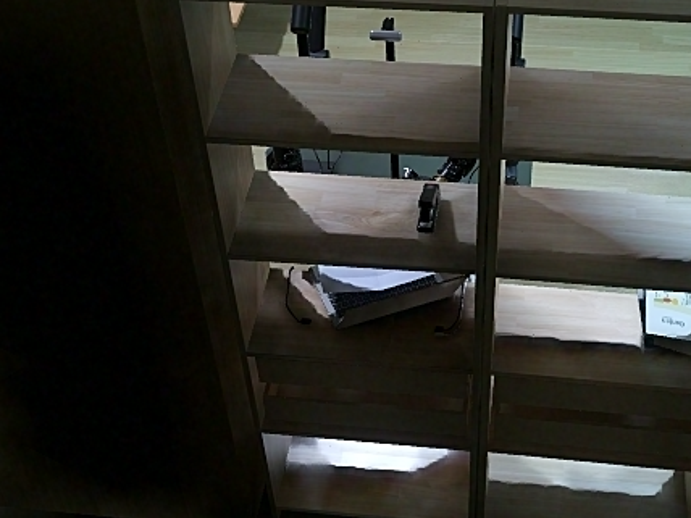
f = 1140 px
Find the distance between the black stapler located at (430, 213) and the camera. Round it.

9 ft.

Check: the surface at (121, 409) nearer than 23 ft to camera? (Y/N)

Y

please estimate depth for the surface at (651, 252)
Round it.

It's roughly 8 ft from the lens.

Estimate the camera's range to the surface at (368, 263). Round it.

About 8 ft from the camera.

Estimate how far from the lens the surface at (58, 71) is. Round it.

7 ft or so.

